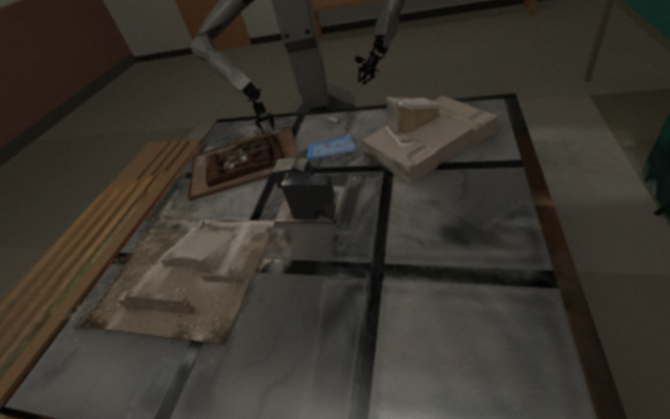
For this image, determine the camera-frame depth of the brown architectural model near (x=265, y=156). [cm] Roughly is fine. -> 196 cm
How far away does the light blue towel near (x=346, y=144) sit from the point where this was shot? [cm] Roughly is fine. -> 193 cm
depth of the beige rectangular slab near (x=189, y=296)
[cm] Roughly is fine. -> 142 cm
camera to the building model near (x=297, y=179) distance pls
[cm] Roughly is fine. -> 148 cm
